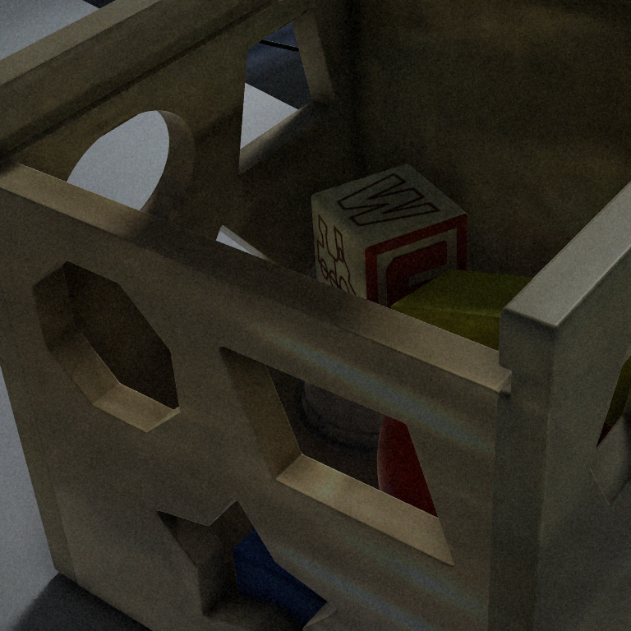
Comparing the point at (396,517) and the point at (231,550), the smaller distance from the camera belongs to the point at (396,517).
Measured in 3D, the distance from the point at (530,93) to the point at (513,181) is 2.8 cm.
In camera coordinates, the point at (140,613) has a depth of 31.9 cm.
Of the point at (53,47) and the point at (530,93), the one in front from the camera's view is the point at (53,47).
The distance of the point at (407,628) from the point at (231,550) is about 9.4 cm.
